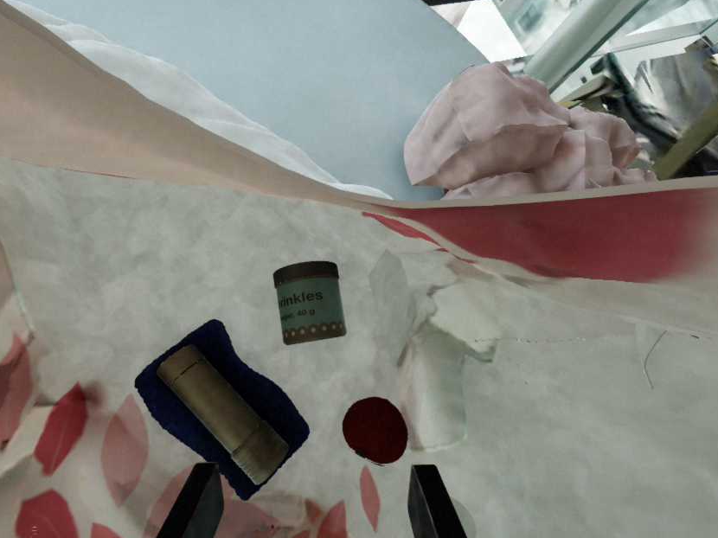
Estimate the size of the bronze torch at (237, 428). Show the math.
Real size ≈ 9.1 cm
Opposite edges: (171, 355), (275, 469)
Size in the image = √((275 - 171)² + (469 - 355)²) = 154 px
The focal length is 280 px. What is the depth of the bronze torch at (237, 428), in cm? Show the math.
Depth = focal length × real size / size in the image = 280 × 9.1 / 154 = 16.5 cm
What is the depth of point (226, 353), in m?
0.19
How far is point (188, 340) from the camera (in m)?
0.19
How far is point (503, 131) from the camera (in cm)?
19.5
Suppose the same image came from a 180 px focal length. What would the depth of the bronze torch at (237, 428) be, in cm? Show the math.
Depth = focal length × real size / size in the image = 180 × 9.1 / 154 = 10.6 cm
